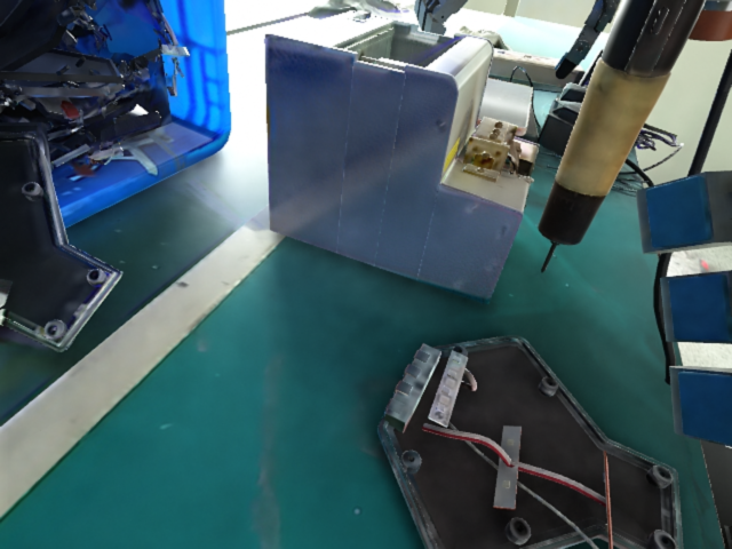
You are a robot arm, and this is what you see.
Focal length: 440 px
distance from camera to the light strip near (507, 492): 20 cm
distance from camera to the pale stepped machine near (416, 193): 29 cm
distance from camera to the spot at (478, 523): 20 cm
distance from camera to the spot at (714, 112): 23 cm
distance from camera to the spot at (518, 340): 29 cm
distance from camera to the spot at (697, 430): 15 cm
